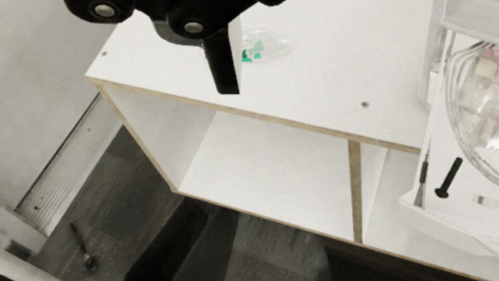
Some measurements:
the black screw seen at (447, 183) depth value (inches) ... 13.4
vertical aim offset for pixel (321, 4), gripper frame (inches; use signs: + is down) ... -9.8
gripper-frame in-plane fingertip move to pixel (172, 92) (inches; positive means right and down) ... (-5.5, -5.7)
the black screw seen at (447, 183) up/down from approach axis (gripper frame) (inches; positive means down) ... -0.5
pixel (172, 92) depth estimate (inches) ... 20.3
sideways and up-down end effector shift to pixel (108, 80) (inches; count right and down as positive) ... (-8.5, -6.6)
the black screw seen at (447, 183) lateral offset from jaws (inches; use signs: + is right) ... 3.4
